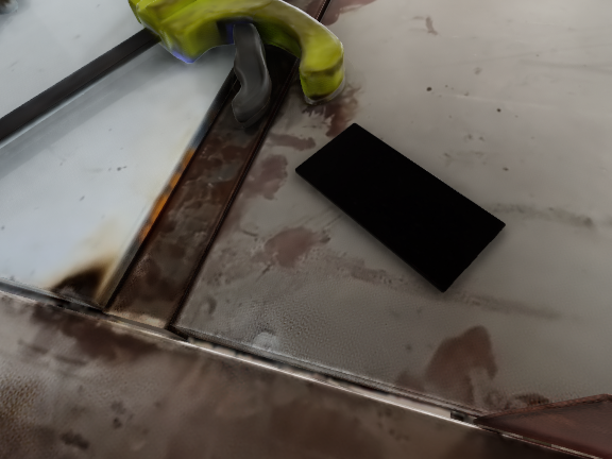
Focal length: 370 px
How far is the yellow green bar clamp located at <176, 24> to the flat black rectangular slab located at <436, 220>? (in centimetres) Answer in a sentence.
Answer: A string stretched from the yellow green bar clamp located at <176, 24> to the flat black rectangular slab located at <436, 220> would measure 22.2 cm.
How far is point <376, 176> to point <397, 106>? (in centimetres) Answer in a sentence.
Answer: A string stretched from point <376, 176> to point <397, 106> would measure 6.3 cm.
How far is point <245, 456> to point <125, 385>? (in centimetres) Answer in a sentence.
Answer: A string stretched from point <245, 456> to point <125, 385> would measure 6.5 cm.
